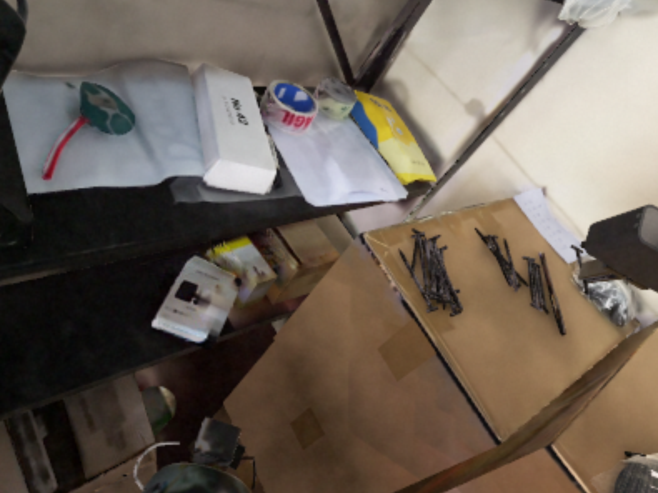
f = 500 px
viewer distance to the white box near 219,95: 0.741 m
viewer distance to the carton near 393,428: 0.658 m
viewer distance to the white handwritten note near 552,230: 0.873 m
